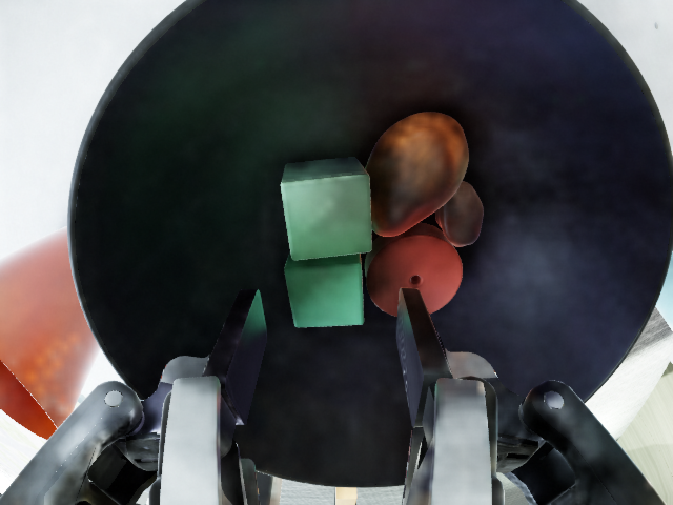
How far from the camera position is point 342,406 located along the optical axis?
0.14m

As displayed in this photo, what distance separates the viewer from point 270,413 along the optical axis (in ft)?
0.41

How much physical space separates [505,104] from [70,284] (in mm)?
172

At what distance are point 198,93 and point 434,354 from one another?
8.5 centimetres

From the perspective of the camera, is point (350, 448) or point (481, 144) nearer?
point (481, 144)

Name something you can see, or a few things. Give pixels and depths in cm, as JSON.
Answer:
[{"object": "green block", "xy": [334, 201], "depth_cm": 9.2}]

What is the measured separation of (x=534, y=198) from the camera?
105 millimetres

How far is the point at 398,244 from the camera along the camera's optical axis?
4.46 inches

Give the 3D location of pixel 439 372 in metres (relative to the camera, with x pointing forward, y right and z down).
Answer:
(0.068, 0.023, 0.027)

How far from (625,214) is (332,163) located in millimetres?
95

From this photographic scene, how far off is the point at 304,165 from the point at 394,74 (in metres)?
0.04

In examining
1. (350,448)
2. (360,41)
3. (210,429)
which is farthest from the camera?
(350,448)

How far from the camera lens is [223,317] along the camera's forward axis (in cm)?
12.6

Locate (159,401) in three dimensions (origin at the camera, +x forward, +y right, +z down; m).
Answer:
(0.063, -0.041, 0.035)

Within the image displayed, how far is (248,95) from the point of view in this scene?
0.271ft

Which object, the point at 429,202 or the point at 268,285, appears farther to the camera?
the point at 268,285

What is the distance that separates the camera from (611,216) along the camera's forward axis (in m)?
0.08

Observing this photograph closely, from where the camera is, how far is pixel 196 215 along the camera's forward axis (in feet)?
0.34
